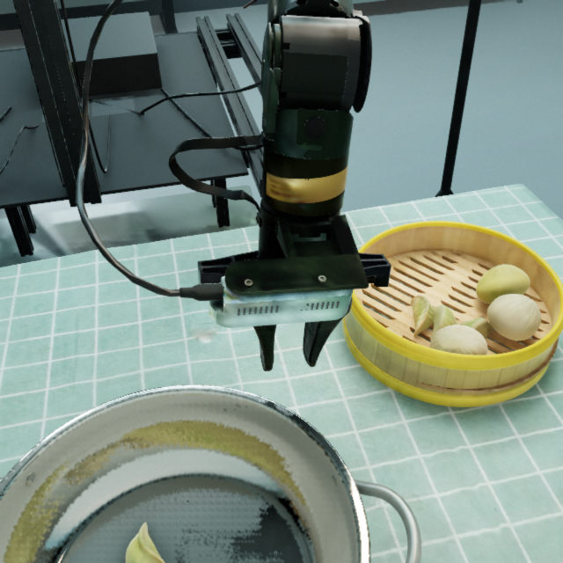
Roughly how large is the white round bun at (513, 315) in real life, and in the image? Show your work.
Real size ≈ 4.8 cm
Opposite edges: (497, 298), (532, 334)
Apparent size = √((532 - 497)² + (334 - 298)²) = 50 px
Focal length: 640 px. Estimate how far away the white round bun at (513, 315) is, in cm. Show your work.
Distance = focal length × real size / apparent size = 640 × 4.8 / 50 = 61.4 cm
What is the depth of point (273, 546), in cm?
50.6
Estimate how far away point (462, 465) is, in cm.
56.0
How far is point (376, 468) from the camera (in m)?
0.561
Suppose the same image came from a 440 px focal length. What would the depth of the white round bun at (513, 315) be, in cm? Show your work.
Distance = focal length × real size / apparent size = 440 × 4.8 / 50 = 42.2 cm
